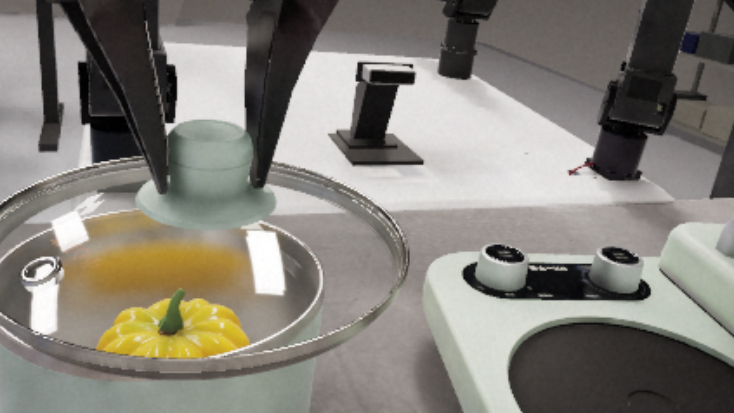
Input: What's the camera depth reading for the clear lid at pixel <252, 254>? Answer in metres. Return JSON.
Output: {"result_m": 0.221}
Input: Which one's further back, the spot at pixel <49, 349> or the spot at pixel <373, 101>? Return JSON.
Output: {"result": "spot at pixel <373, 101>"}
Input: please estimate depth for the spot at pixel <523, 139>
Answer in metres. Return JSON.
Output: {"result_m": 0.950}
